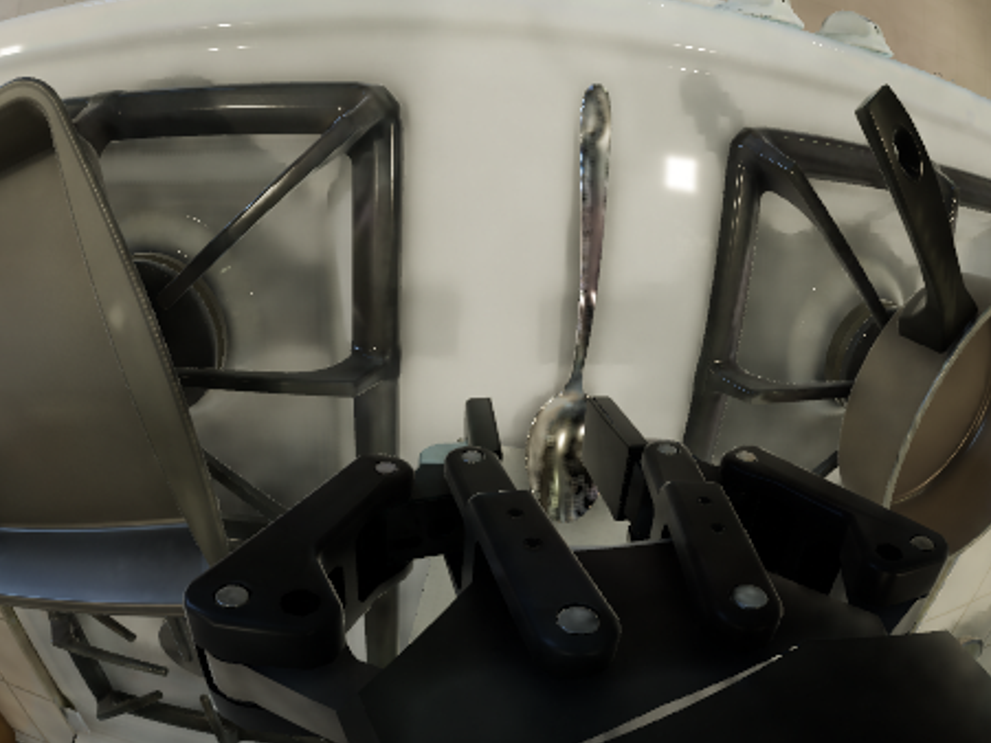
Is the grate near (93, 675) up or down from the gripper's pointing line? down
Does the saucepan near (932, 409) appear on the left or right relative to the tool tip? right
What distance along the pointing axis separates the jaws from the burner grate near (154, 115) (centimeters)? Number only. 7
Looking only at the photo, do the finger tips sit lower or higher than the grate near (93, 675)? higher
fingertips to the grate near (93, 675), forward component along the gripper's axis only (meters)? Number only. 0.10
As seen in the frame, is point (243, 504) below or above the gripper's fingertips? below
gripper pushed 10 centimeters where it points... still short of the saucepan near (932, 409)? no
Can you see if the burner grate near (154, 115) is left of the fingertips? yes
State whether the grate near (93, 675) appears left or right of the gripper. left
